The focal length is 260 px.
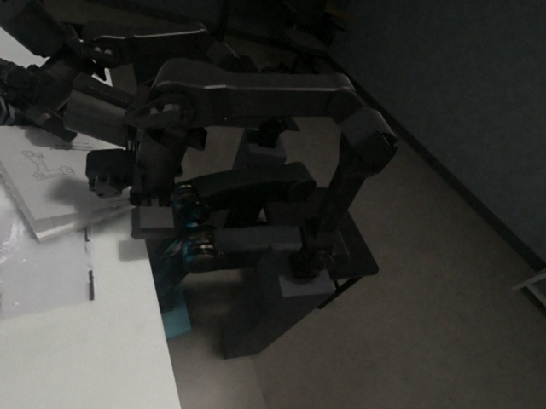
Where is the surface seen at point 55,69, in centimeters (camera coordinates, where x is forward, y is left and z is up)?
(44.5, 36.9, 23.0)

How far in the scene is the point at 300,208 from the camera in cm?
106.1

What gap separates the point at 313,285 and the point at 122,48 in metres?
0.62

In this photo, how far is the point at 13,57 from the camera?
62.2cm

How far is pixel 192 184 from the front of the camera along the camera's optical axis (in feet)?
2.68

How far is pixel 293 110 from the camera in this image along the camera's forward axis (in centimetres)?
30.5

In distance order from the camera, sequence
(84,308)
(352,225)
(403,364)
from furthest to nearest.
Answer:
1. (403,364)
2. (352,225)
3. (84,308)

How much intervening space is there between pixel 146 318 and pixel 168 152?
0.23 meters

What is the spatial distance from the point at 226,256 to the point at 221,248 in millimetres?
27

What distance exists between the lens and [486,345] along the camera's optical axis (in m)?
1.52

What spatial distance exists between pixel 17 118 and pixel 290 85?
0.47 m

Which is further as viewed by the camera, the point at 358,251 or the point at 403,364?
the point at 403,364

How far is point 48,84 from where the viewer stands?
44.4 cm

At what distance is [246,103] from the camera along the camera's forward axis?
0.965ft

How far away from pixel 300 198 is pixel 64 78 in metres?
0.79

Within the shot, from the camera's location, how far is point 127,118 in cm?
27.6

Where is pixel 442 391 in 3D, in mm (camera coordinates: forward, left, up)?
(1244, -805, -890)

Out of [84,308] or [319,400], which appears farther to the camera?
[319,400]

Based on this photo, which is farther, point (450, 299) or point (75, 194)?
point (450, 299)

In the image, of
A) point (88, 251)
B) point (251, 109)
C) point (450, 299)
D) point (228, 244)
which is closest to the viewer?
point (251, 109)

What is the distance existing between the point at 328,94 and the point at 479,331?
6.381 feet

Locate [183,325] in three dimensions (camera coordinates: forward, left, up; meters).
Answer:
(1.016, 0.346, -0.469)

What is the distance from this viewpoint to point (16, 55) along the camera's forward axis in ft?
2.06
